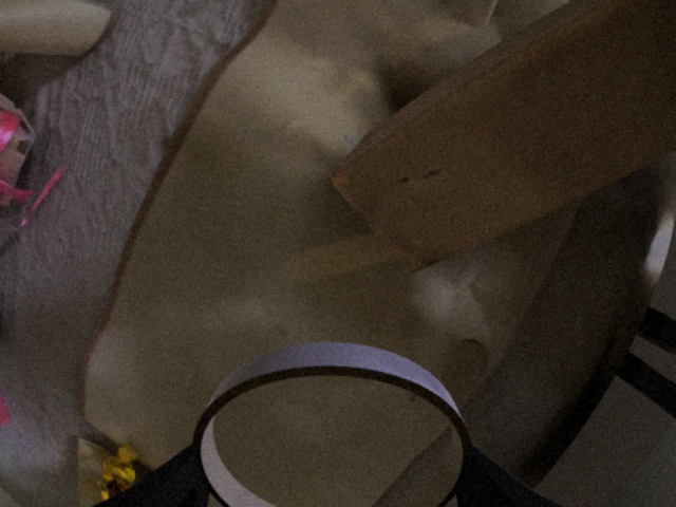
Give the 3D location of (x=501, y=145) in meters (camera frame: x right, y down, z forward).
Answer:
(0.061, -0.040, 0.110)

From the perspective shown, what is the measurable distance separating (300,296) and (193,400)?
0.431 feet

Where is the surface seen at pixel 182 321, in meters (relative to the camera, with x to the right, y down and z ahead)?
(-0.115, 0.050, 0.225)

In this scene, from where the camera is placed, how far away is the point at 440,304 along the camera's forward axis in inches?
8.72

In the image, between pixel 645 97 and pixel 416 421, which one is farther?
pixel 416 421

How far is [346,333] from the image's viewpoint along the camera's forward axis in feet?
0.74

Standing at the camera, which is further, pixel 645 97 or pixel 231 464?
pixel 231 464

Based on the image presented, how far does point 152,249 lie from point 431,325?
20.6cm

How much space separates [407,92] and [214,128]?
0.13 meters

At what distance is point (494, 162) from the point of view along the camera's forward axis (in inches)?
4.52

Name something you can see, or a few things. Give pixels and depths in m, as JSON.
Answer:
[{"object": "pink ribbon strand", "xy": [52, 181], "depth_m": 0.205}, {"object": "white tape roll", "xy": [402, 372], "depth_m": 0.074}, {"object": "cardboard box", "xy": [450, 184], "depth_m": 0.128}]

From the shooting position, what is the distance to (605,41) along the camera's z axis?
70mm

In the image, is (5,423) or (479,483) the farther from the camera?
(5,423)

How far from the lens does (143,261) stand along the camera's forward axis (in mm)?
217

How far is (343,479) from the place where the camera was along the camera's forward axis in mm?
244

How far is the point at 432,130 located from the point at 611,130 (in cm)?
7.0

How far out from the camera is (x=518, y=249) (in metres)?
0.21

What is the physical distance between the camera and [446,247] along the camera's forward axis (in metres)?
0.15
